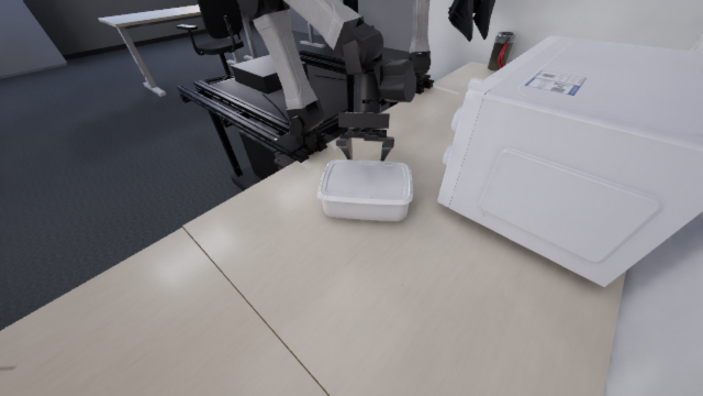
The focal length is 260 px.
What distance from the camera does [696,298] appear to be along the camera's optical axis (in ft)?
0.897

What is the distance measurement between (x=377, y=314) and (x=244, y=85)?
115.3 cm

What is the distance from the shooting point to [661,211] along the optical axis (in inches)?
12.12

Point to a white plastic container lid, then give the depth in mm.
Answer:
(359, 188), 521 mm

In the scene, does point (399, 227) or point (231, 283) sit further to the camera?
point (399, 227)

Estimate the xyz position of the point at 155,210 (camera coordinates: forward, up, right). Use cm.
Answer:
(167.3, -8.2, -127.5)

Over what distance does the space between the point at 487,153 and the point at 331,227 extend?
317mm

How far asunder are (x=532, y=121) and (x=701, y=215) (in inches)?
9.99

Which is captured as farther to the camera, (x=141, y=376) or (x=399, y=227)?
(x=399, y=227)

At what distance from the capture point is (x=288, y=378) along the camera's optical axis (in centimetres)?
34.4

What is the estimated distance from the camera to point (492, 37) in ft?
3.935

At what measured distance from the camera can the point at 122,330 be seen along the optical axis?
0.398 meters

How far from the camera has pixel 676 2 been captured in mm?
821

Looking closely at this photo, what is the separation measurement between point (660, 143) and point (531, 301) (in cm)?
26.3

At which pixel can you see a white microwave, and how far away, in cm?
(584, 158), 33.3 cm

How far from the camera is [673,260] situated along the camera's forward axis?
343mm

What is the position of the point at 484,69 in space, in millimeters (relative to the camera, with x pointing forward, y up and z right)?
(1207, 601, 627)

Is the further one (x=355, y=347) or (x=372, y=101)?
(x=372, y=101)

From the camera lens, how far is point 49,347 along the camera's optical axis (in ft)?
1.260
